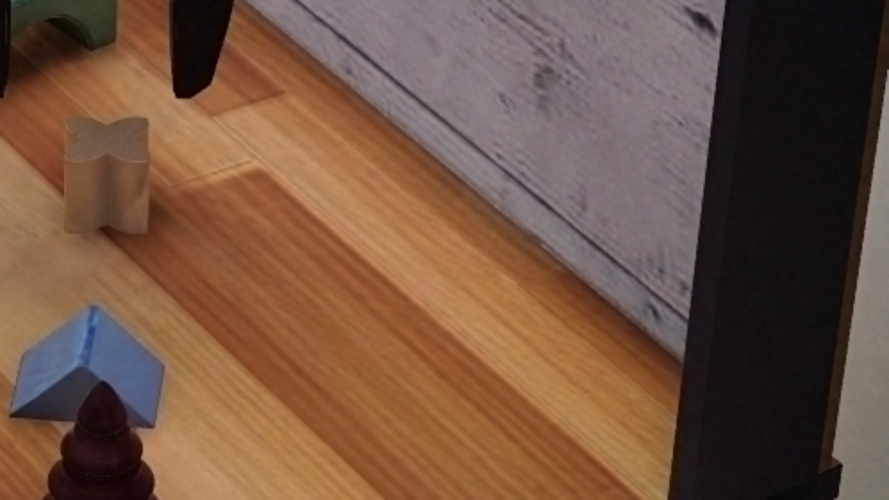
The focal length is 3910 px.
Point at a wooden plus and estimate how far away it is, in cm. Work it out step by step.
Pixel: (97, 158)
Opposite edges: (107, 125), (107, 224)
Size in pixels = 224 - 125 = 99 px
True size ≈ 2.9 cm
Distance from the camera = focal length × true size / size in pixels = 3910 × 2.9 / 99 = 114.5 cm
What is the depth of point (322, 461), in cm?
105.4
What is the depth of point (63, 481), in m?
1.006
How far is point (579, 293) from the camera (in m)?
1.123
